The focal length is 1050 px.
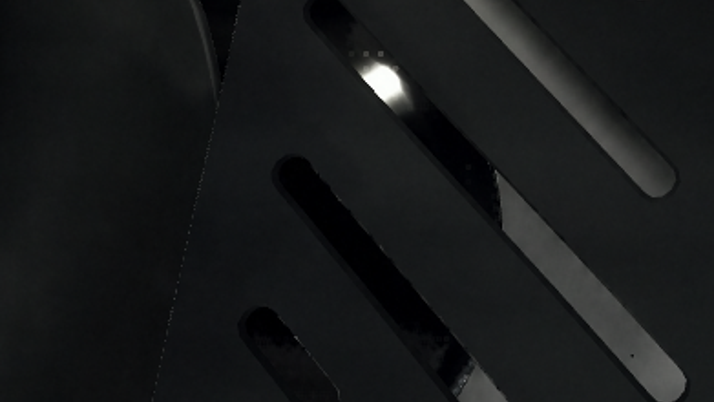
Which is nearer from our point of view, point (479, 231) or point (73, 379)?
point (479, 231)

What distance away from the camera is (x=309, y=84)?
0.460ft

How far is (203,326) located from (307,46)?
0.130ft

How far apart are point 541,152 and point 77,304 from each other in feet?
0.256

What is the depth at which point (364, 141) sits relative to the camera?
5.34 inches

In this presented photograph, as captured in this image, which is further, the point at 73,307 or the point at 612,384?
the point at 73,307

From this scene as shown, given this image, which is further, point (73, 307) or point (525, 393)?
point (73, 307)

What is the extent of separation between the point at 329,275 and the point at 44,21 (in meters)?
0.067

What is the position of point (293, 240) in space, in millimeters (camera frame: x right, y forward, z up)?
(-8, 134, -5)

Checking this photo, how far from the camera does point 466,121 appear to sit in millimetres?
133

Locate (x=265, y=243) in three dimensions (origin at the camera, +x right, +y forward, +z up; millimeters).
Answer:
(-12, 135, -6)

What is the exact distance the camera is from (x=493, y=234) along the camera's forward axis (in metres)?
0.128

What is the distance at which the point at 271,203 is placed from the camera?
0.136 meters

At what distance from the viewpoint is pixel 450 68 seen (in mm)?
136

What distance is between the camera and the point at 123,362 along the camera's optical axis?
0.155 meters

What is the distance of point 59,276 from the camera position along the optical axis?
167mm

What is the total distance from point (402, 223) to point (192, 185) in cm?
3.7

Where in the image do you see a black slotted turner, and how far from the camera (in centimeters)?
[705,260], 12.1 centimeters
